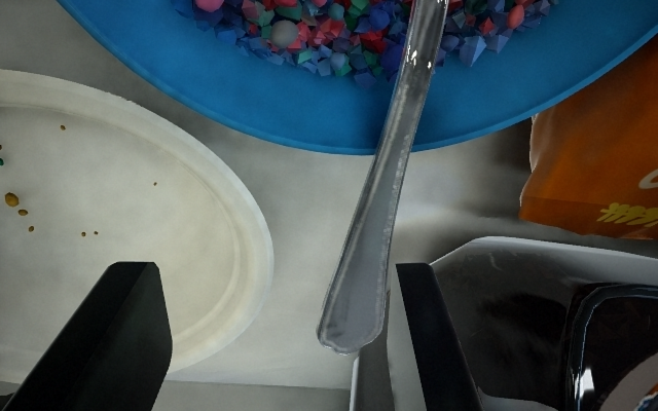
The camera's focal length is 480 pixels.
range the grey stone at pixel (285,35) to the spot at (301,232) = 0.135 m
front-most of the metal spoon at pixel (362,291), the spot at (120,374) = the spot at (120,374)
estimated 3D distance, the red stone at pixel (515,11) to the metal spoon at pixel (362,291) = 0.097 m
